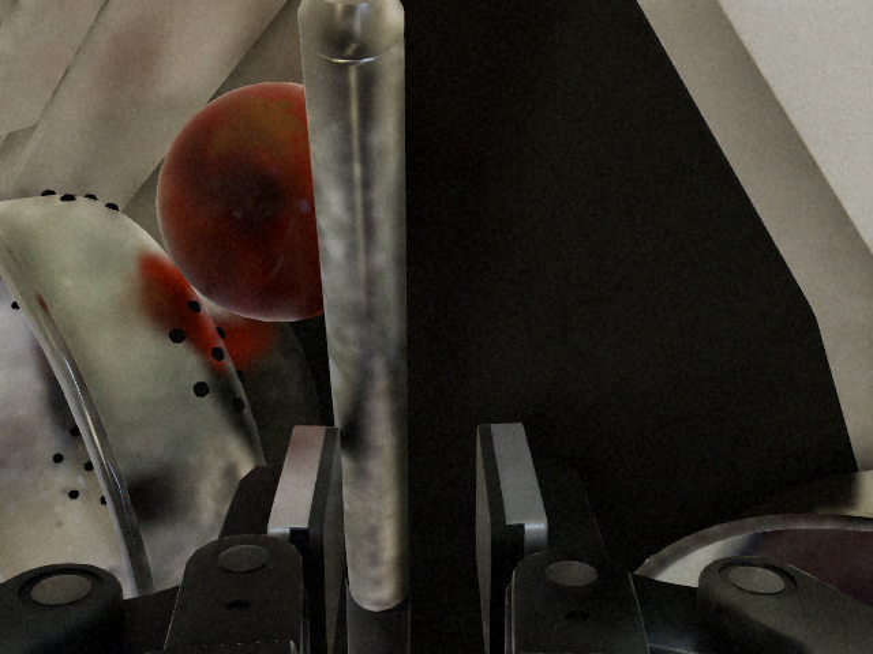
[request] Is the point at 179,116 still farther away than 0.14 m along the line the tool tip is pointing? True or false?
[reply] false
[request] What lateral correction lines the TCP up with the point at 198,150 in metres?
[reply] left: 0.031 m
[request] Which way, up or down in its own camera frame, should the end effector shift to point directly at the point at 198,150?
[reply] up
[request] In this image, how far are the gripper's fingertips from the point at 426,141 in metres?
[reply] 0.055 m
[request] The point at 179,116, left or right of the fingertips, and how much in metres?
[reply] left: 0.047 m
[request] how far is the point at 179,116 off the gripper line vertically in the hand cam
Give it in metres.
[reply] up: 0.048 m
